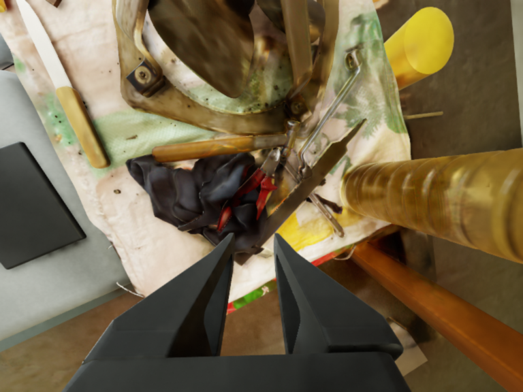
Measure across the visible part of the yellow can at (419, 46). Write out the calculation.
Physical span ≈ 14.1 cm
Edge pixels: (407, 21), (433, 73)
Span in pixels = √((433 - 407)² + (73 - 21)²) = 58 px
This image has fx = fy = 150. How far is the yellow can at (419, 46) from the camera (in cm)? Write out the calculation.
Distance = focal length × physical span / span in pixels = 150 × 14.1 / 58 = 36.5 cm
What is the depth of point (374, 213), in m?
0.212
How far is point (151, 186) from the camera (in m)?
0.207
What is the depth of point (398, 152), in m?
0.266
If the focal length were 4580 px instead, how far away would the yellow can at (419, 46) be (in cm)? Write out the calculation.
Distance = focal length × physical span / span in pixels = 4580 × 14.1 / 58 = 1113.4 cm
